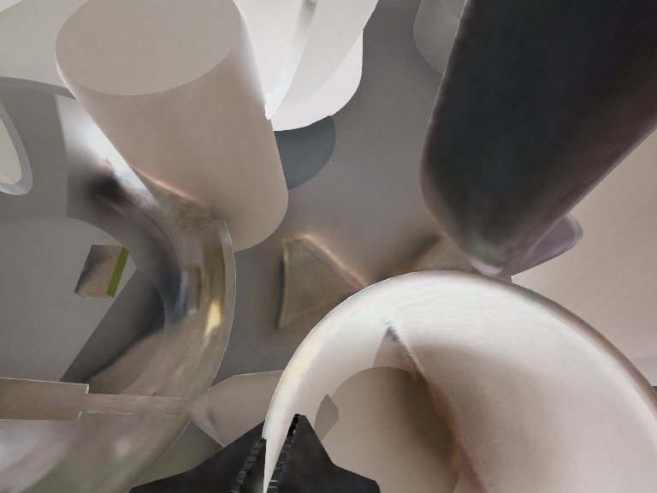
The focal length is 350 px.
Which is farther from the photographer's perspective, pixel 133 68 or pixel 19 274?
pixel 19 274

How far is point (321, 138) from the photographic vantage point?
0.21 metres

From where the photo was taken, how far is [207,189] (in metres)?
0.13

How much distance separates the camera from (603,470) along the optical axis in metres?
0.07

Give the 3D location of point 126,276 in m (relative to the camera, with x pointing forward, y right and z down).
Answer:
(0.174, -0.100, 0.015)

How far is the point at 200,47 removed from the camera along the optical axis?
10.2 centimetres

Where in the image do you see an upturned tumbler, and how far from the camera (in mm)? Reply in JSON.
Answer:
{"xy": [210, 87], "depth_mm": 99}

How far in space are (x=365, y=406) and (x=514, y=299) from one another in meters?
0.10

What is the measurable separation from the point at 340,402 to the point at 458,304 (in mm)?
84

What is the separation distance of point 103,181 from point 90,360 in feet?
0.27

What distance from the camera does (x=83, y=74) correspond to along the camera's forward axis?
0.319 ft

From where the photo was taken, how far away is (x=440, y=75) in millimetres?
233

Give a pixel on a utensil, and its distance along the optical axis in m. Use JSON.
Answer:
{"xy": [65, 395], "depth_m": 0.124}

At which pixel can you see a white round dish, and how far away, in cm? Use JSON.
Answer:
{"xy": [324, 42], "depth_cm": 10.9}

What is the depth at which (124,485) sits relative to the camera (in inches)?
4.54

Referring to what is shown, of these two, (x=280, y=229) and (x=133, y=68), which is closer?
(x=133, y=68)

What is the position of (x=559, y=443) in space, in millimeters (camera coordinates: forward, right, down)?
(88, 58, 50)

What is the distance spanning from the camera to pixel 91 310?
16.5 centimetres

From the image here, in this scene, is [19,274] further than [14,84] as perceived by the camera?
Yes

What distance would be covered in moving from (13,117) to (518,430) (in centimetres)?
22.4
